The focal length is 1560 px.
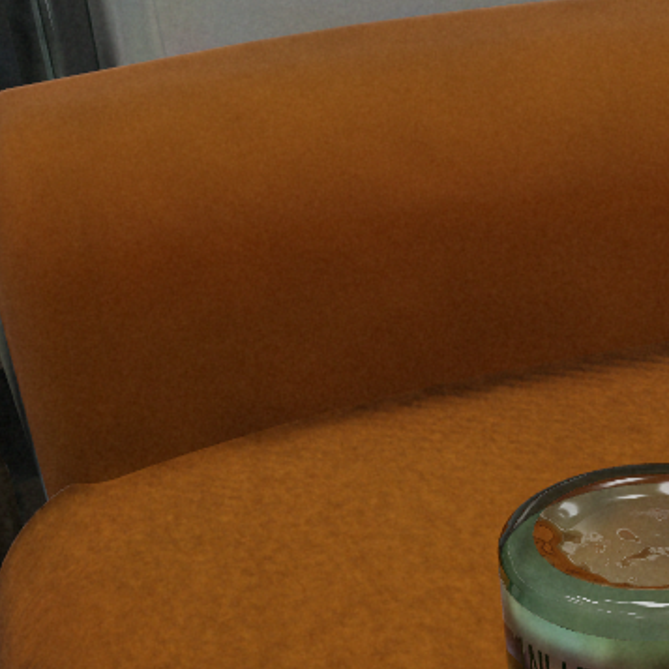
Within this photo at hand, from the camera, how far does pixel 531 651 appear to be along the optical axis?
0.408 m

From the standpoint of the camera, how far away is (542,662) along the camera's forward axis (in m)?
0.405

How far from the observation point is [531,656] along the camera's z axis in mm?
409

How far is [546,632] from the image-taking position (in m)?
0.399

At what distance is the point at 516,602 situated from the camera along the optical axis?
0.409 meters

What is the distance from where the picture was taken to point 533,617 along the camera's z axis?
402 millimetres

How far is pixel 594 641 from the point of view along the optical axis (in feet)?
1.277

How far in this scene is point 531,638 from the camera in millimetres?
406
